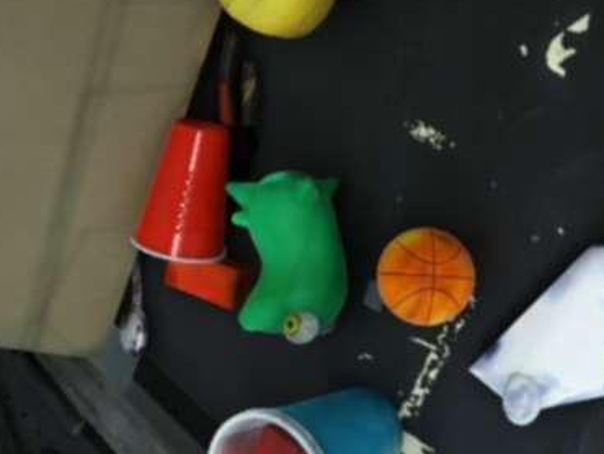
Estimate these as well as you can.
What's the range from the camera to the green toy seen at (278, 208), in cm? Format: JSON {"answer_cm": 53.8}
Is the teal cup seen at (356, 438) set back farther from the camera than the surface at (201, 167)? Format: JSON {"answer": false}
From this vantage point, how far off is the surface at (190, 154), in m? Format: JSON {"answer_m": 0.586}
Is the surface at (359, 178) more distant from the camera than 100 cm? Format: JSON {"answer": false}
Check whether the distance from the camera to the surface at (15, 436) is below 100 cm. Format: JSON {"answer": true}
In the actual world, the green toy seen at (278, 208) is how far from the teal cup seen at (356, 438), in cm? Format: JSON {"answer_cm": 15.9}
